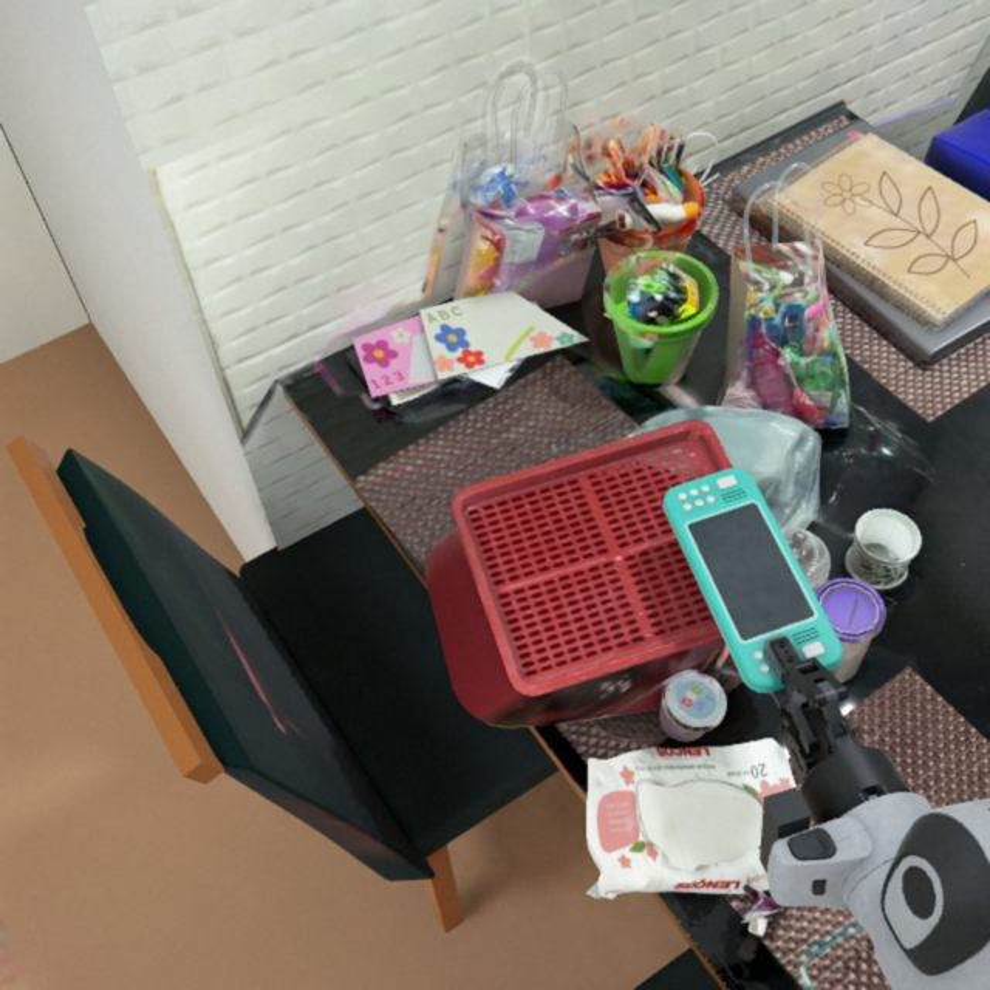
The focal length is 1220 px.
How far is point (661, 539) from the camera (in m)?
1.18
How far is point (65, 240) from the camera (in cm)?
224.0
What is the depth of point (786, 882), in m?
0.88
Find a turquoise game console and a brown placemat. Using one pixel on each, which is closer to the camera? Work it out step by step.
Turquoise game console: at (743, 596), depth ≈ 105.1 cm
Brown placemat: at (964, 368), depth ≈ 143.5 cm
Comparison: 105.1 < 143.5
Closer: turquoise game console
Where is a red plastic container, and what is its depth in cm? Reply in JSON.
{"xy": [566, 594], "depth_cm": 115.2}
